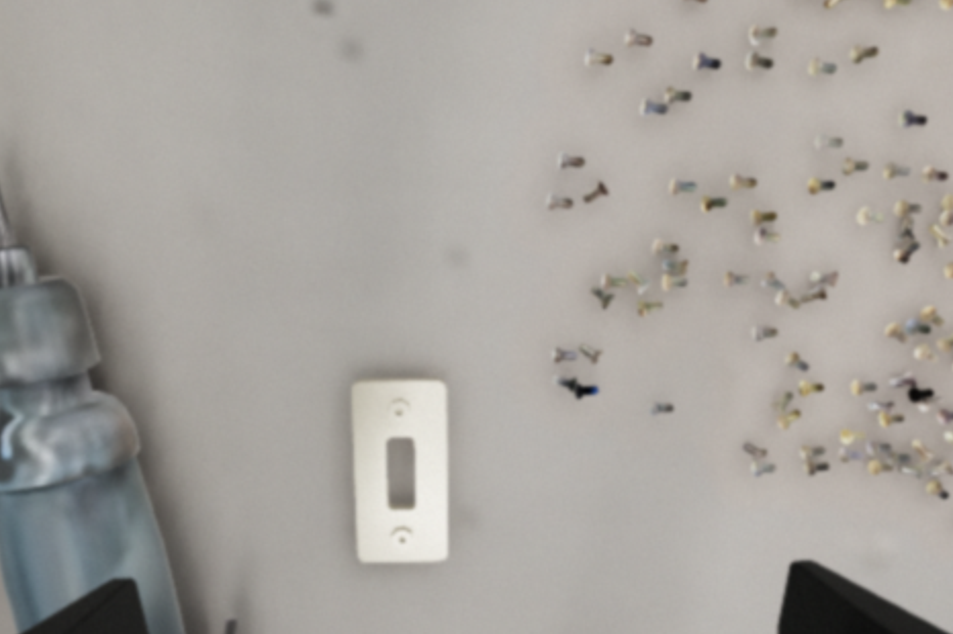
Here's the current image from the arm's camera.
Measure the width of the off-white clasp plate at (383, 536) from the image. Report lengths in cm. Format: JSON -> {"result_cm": 2.3}
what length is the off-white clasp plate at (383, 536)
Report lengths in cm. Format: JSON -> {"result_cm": 4.8}
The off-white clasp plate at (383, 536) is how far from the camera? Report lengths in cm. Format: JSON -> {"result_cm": 20.4}
